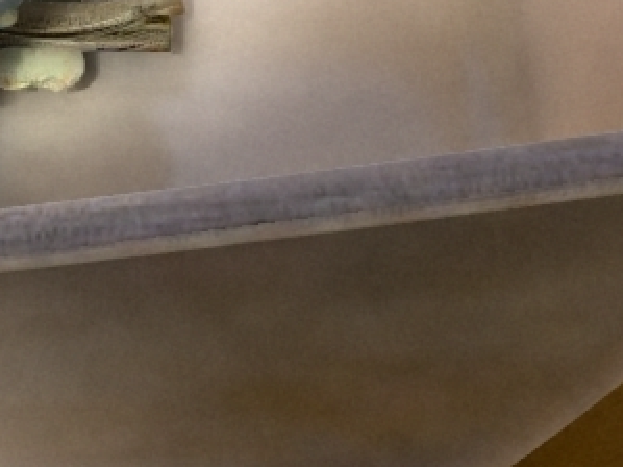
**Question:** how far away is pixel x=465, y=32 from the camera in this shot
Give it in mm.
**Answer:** 187 mm

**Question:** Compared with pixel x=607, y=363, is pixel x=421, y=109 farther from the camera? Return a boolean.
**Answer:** true

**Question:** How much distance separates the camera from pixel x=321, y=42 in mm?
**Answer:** 187 mm

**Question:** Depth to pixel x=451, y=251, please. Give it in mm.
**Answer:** 47 mm

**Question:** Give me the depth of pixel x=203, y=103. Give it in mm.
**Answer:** 180 mm

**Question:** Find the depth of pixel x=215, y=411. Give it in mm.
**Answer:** 70 mm

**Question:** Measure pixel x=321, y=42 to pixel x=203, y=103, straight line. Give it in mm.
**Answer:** 26 mm

